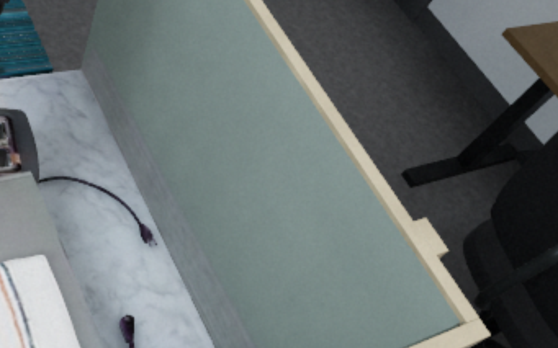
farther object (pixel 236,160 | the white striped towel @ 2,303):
pixel 236,160
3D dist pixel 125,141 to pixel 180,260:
247 mm
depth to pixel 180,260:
1061 mm
